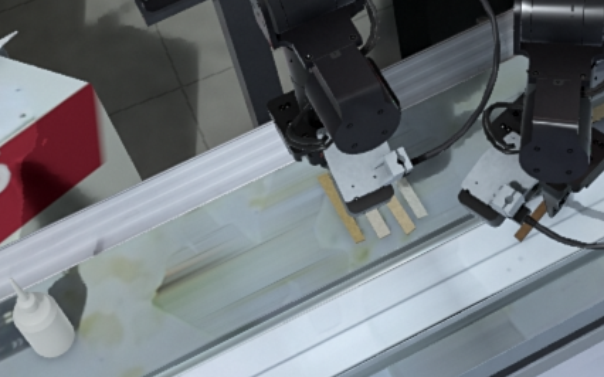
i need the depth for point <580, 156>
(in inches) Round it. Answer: 42 inches
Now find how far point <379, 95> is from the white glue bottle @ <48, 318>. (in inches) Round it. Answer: 15 inches
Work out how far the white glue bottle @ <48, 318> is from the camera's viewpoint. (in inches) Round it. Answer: 49 inches
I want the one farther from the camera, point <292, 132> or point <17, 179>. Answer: Point <17, 179>
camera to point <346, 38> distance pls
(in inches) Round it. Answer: 42 inches
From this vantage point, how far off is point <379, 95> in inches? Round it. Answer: 41 inches
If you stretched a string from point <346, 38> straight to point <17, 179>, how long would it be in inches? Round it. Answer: 41 inches
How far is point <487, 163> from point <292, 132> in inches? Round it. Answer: 7 inches
